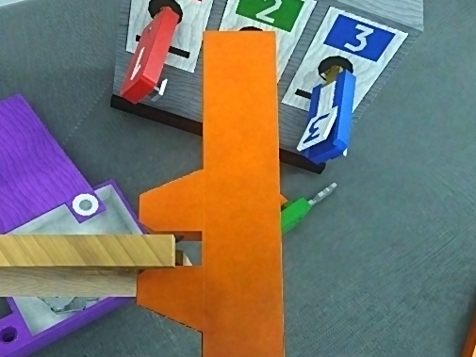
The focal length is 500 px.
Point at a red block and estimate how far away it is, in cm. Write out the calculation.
Location: (167, 21)
Edge pixels: (138, 101), (171, 10)
Size in the image = √((171 - 138)² + (101 - 10)²) = 97 px
Physical size ≈ 7.2 cm
Depth = focal length · physical size / size in the image = 500 · 7.2 / 97 = 37.1 cm
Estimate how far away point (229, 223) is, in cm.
10.2
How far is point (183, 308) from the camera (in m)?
0.099
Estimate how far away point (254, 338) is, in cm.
9.8
